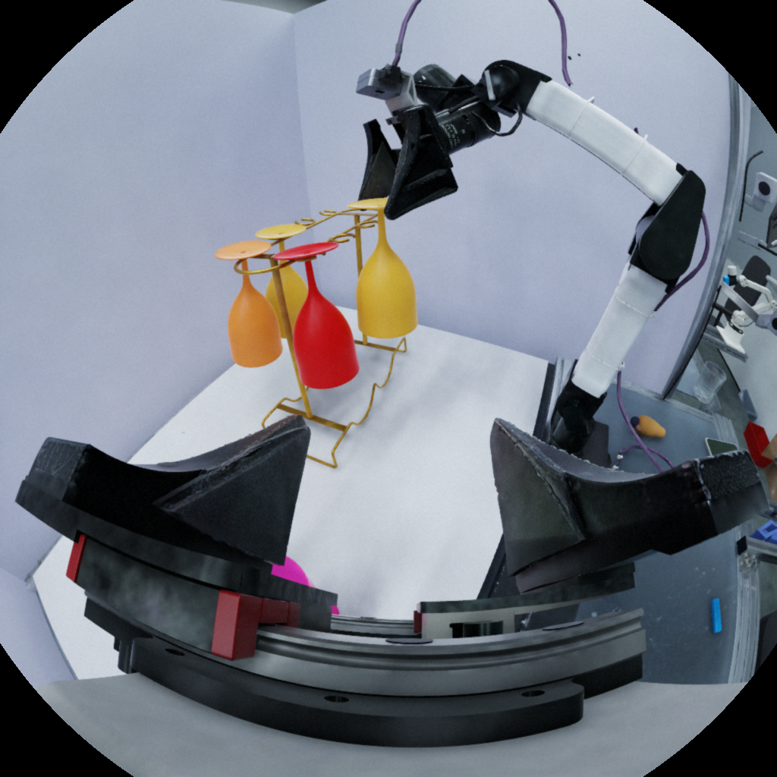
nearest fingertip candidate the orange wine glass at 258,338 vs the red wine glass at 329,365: red wine glass
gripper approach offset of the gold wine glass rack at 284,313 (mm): 242
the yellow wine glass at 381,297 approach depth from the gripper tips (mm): 235
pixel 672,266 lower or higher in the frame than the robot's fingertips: higher
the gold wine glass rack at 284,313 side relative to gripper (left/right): left
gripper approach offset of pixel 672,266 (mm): 173
